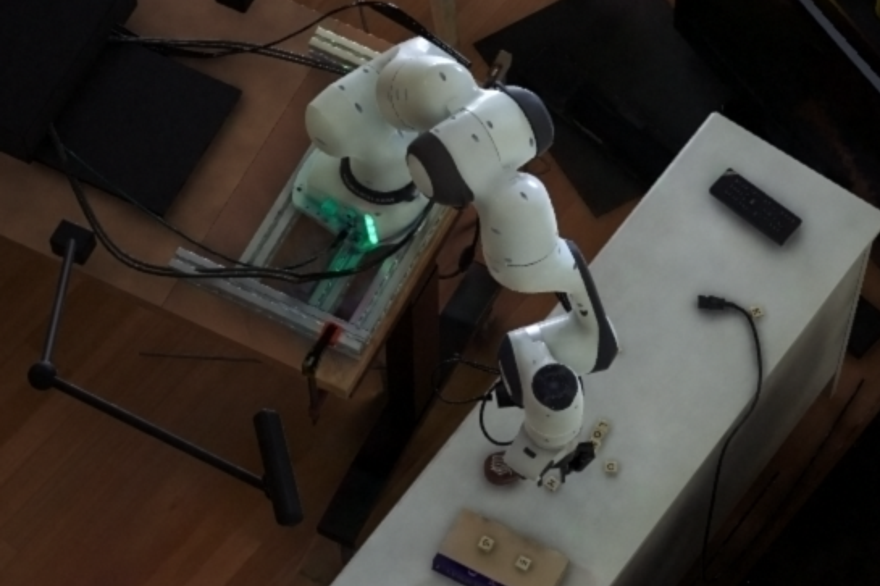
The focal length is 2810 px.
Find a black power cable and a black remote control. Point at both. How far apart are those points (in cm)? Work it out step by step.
Black power cable: pixel (704, 302), depth ~ 468.6 cm
Black remote control: pixel (762, 207), depth ~ 476.5 cm
Offset across the image ~ 19.4 cm
Depth offset = 476.5 - 468.6 = 7.9 cm
Distance = sqrt(offset across the image**2 + depth offset**2) = sqrt(19.4**2 + 7.9**2) = 20.9 cm
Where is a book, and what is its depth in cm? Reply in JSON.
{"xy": [522, 585], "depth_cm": 444.2}
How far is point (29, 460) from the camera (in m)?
5.212
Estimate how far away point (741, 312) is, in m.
4.705
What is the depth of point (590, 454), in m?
4.409
